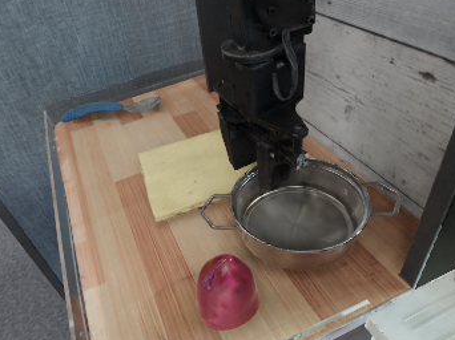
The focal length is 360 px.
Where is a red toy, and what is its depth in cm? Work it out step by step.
Position in the image: (216, 306)
Endpoints: (195, 300), (255, 283)
Apparent span = √((255 − 195)² + (300 − 283)²) = 62 px
Physical span ≈ 3.9 cm
Distance from the camera = focal length × physical span / apparent span = 360 × 3.9 / 62 = 22.6 cm
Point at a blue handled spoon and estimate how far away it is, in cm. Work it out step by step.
Position in the image: (149, 105)
Endpoints: (63, 114), (158, 102)
Apparent span = √((158 − 63)² + (114 − 102)²) = 96 px
Physical span ≈ 12.4 cm
Distance from the camera = focal length × physical span / apparent span = 360 × 12.4 / 96 = 46.5 cm
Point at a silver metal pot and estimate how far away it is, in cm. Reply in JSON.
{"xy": [315, 223], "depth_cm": 27.9}
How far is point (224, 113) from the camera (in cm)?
27.3
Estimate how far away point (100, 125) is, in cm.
45.2
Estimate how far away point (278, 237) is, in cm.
27.5
